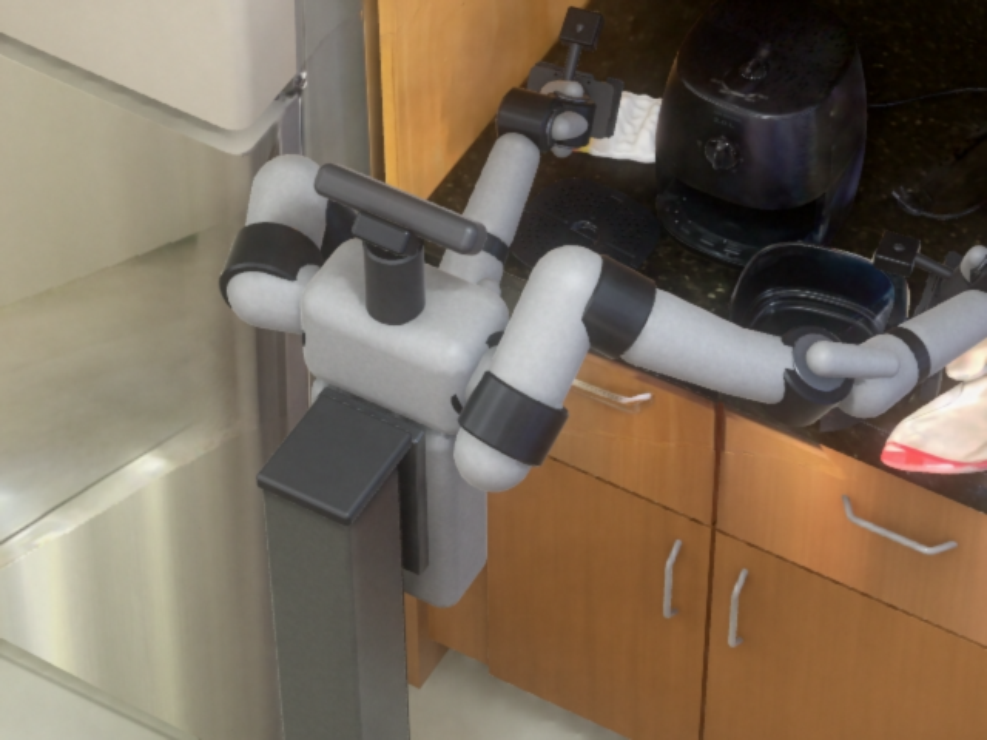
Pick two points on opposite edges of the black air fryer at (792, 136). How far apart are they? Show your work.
Physical size ≈ 24.3 cm
Edges: (655, 136), (866, 136)
Size in pixels = 866 − 655 = 211 px
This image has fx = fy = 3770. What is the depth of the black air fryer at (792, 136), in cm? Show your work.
Distance = focal length × physical size / size in pixels = 3770 × 24.3 / 211 = 434.2 cm
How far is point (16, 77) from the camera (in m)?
4.252
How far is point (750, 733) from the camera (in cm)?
476.3
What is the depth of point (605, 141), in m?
4.476
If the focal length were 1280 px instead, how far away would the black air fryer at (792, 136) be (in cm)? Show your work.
Distance = focal length × physical size / size in pixels = 1280 × 24.3 / 211 = 147.4 cm
